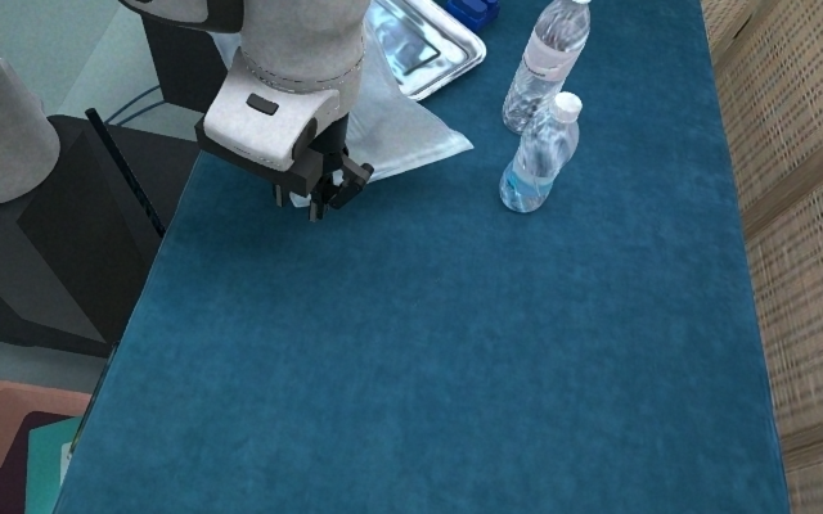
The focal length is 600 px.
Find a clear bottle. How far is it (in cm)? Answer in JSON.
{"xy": [536, 90], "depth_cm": 75.2}
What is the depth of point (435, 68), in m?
0.864
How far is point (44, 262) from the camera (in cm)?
73.0
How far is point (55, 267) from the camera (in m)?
0.752
